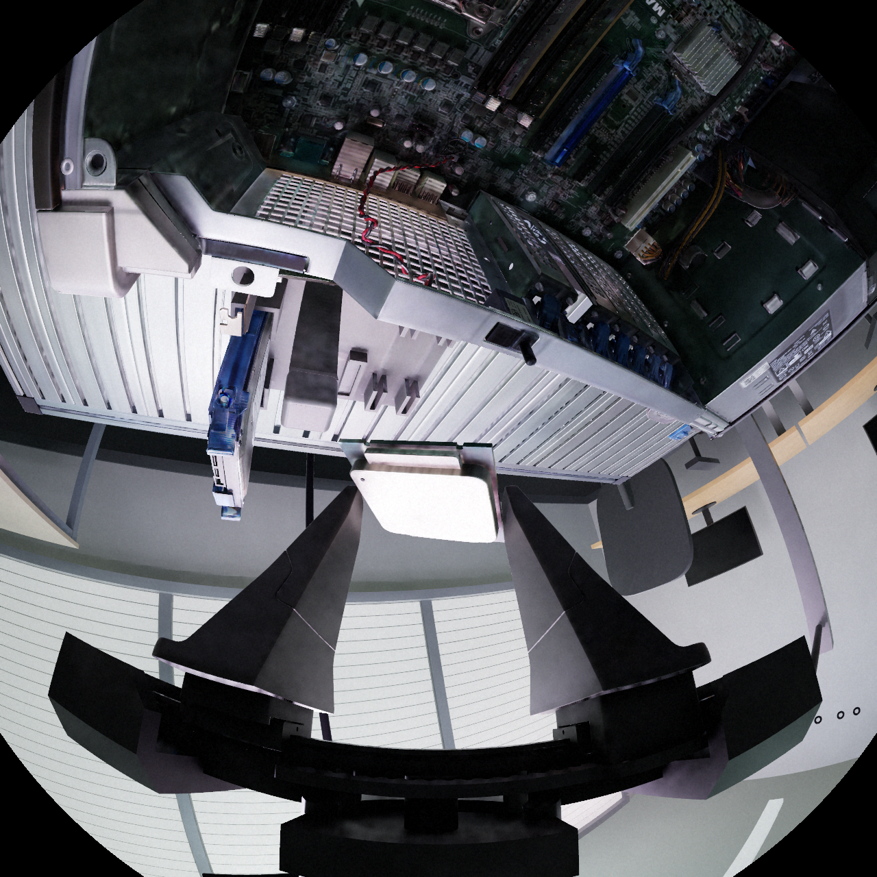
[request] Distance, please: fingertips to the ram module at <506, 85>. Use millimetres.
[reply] ~212 millimeters
